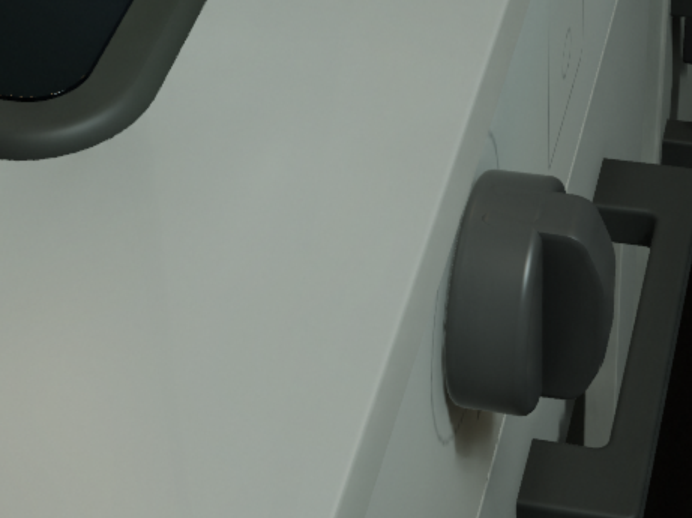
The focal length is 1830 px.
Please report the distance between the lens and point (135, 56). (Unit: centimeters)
24.5 cm.
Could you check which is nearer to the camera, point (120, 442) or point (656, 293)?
Point (120, 442).
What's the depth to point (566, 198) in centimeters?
29.0 cm.
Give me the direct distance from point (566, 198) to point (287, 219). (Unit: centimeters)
7.8 cm.
